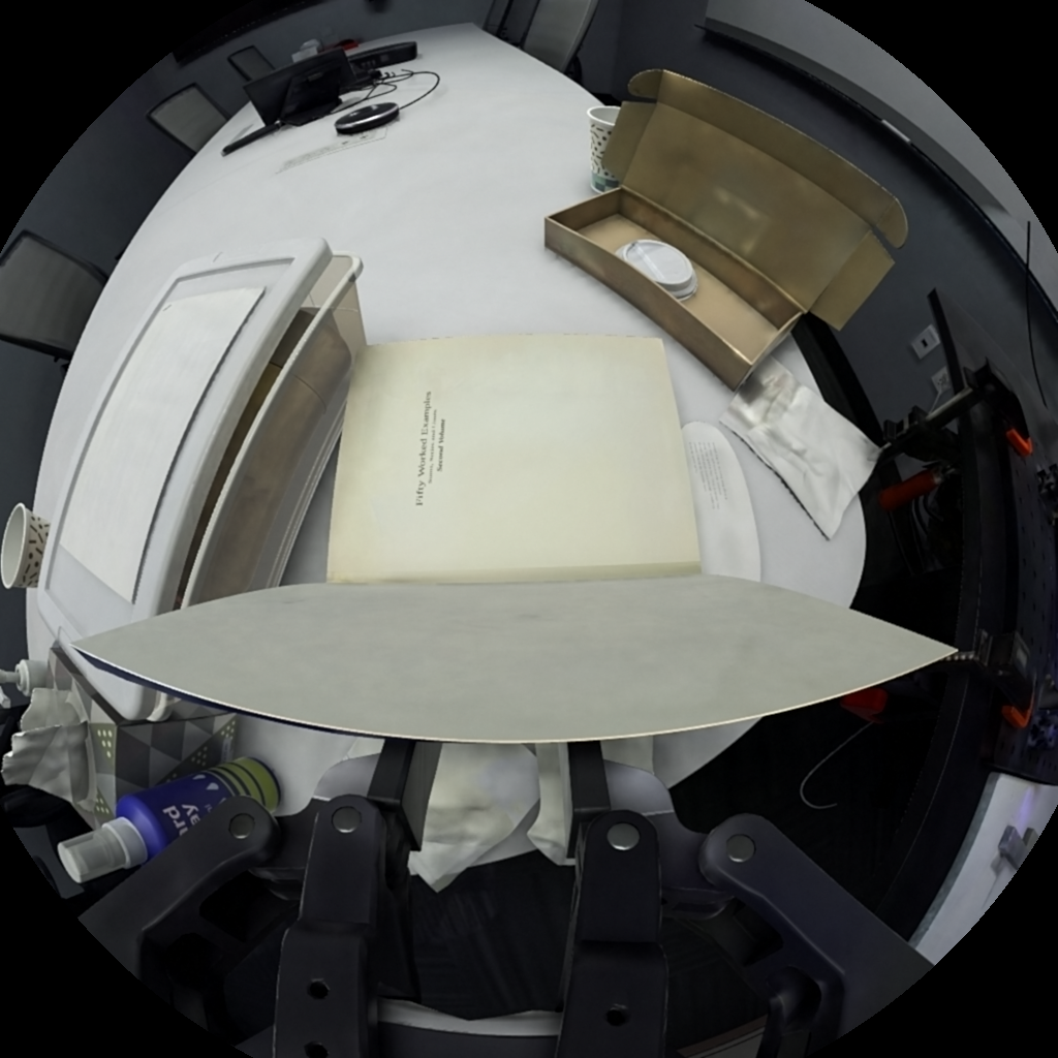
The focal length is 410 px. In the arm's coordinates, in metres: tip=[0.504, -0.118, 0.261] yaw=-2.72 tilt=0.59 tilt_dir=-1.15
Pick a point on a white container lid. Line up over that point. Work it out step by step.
White container lid: pixel (227, 390)
Going straight down, the gripper lands at: (517, 660)
Gap right in the picture ≈ -0.161 m
Gap up in the picture ≈ 0.139 m
Picture right, in the arm's axes = (cos(yaw), sin(yaw)) = (cos(-2.72), sin(-2.72)) = (-0.912, -0.409)
Picture up, in the arm's axes = (-sin(yaw), cos(yaw)) = (0.409, -0.912)
Move = gap right * picture right + gap up * picture up = -0.161 * (-0.912, -0.409) + 0.139 * (0.409, -0.912) = (0.204, -0.061) m
Target = tip + move = (0.504, -0.118) + (0.204, -0.061) = (0.708, -0.179) m
Length of the move = sqrt(0.204^2 + (-0.061)^2) = 0.213 m
Lined up to begin with (within 0.02 m)? 0.213 >= 0.02, so no
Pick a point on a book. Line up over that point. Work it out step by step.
Book: pixel (514, 477)
Going straight down, the gripper lands at: (517, 660)
Gap right in the picture ≈ -0.002 m
Gap up in the picture ≈ 0.115 m
Picture right, in the arm's axes = (cos(yaw), sin(yaw)) = (cos(-2.72), sin(-2.72)) = (-0.912, -0.409)
Picture up, in the arm's axes = (-sin(yaw), cos(yaw)) = (0.409, -0.912)
Move = gap right * picture right + gap up * picture up = -0.002 * (-0.912, -0.409) + 0.115 * (0.409, -0.912) = (0.049, -0.104) m
Target = tip + move = (0.504, -0.118) + (0.049, -0.104) = (0.553, -0.222) m
Length of the move = sqrt(0.049^2 + (-0.104)^2) = 0.115 m
Lined up to begin with (within 0.02 m)? 0.115 >= 0.02, so no
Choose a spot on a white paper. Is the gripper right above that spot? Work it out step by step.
White paper: pixel (163, 401)
Going straight down, the gripper lands at: (517, 660)
Gap right in the picture ≈ -0.229 m
Gap up in the picture ≈ 0.144 m
Picture right, in the arm's axes = (cos(yaw), sin(yaw)) = (cos(-2.72), sin(-2.72)) = (-0.912, -0.409)
Picture up, in the arm's axes = (-sin(yaw), cos(yaw)) = (0.409, -0.912)
Move = gap right * picture right + gap up * picture up = -0.229 * (-0.912, -0.409) + 0.144 * (0.409, -0.912) = (0.268, -0.038) m
Target = tip + move = (0.504, -0.118) + (0.268, -0.038) = (0.772, -0.156) m
Length of the move = sqrt(0.268^2 + (-0.038)^2) = 0.271 m
Lined up (within 0.02 m)? 0.271 >= 0.02, so no
